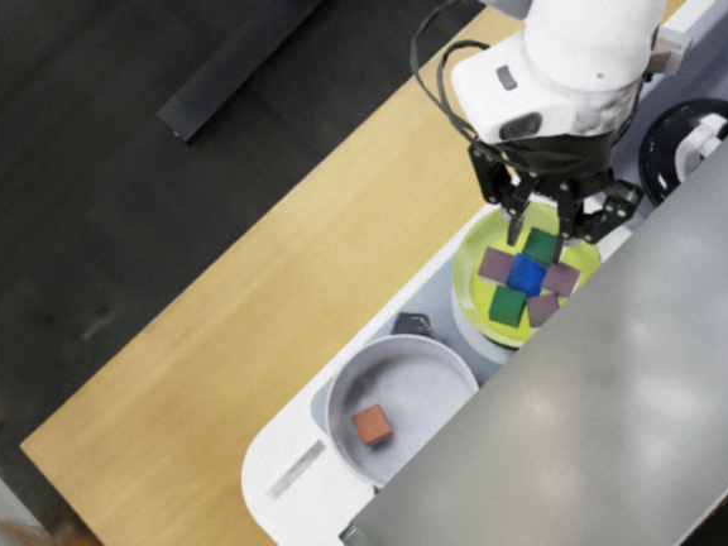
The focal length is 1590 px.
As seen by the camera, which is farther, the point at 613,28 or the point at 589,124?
the point at 589,124

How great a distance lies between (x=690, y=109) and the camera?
1.389 m

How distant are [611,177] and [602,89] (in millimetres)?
131

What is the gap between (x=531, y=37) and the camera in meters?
1.088

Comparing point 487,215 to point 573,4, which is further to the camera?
point 487,215

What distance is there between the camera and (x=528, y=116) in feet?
3.573

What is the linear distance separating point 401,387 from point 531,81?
0.324 m

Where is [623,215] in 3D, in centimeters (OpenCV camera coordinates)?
(19.4, -4.3, 119.1)

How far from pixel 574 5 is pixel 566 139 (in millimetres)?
129

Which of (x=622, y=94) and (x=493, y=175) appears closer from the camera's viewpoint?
(x=622, y=94)

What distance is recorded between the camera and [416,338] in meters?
1.261

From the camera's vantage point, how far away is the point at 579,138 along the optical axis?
3.691 ft

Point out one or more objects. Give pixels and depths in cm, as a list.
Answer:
- purple-brown block (497, 269): 129.7 cm
- green block (508, 305): 128.9 cm
- reddish-brown block (369, 420): 128.3 cm

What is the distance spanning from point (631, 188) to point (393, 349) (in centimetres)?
23.9

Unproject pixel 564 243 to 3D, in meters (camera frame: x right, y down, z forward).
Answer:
(0.158, -0.023, 1.254)

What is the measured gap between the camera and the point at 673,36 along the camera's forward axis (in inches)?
46.62

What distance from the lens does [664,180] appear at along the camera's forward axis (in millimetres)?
1378

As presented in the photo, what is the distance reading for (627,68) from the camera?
1.073m
